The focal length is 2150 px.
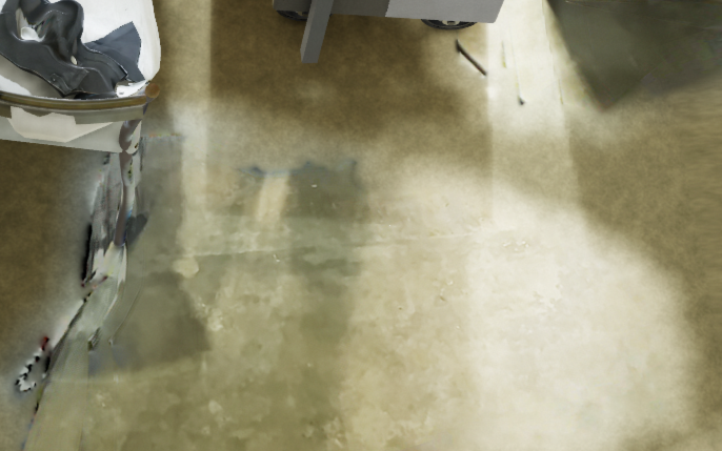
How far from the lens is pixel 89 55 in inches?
180.53

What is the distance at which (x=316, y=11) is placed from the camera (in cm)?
523.3

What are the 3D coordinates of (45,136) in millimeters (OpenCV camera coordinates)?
(-694, -197, 4744)

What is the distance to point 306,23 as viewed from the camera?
5.370 meters

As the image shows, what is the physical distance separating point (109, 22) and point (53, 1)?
0.132m

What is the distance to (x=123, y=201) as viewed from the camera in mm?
5044

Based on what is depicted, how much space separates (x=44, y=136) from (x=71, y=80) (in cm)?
29.4

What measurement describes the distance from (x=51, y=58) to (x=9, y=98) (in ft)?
0.690

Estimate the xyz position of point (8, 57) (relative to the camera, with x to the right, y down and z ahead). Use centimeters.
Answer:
(-73.3, -35.1, 448.9)

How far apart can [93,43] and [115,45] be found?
47 millimetres

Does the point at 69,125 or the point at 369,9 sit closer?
the point at 69,125

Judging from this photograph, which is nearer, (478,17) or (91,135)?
(91,135)

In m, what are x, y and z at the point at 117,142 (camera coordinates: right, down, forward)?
(-0.548, -0.187, 4.848)

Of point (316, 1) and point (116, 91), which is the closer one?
point (116, 91)

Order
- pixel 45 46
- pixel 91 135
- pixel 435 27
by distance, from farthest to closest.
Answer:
1. pixel 435 27
2. pixel 91 135
3. pixel 45 46

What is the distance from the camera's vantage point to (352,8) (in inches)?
209.35

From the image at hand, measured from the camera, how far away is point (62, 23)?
454.0cm

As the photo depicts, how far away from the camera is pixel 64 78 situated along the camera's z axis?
4478 mm

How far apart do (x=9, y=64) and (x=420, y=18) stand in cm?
121.9

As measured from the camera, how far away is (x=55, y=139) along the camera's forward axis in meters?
4.781

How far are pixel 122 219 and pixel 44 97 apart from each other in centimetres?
63.2

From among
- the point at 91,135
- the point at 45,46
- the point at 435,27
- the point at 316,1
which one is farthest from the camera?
the point at 435,27

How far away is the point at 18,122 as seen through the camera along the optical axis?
4.643 metres
